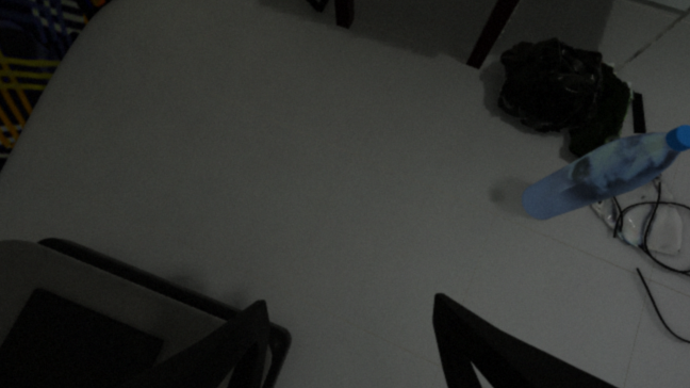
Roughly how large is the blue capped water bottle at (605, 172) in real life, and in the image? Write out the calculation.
True size: about 26.0 cm
Endpoints: (524, 206), (668, 146)
Size in pixels = sqrt((668 - 524)^2 + (206 - 146)^2) = 156 px
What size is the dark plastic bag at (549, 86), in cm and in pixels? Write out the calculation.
True size: about 17.9 cm
Endpoints: (549, 39), (549, 130)
Size in pixels = 130 - 39 = 91 px
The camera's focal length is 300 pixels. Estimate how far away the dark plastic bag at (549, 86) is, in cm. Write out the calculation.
Depth = focal length * true size / size in pixels = 300 * 17.9 / 91 = 59.0 cm
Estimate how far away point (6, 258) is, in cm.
43.2
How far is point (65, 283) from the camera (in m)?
0.424
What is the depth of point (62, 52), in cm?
72.7
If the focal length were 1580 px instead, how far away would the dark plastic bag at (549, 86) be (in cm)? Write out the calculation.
Depth = focal length * true size / size in pixels = 1580 * 17.9 / 91 = 310.8 cm
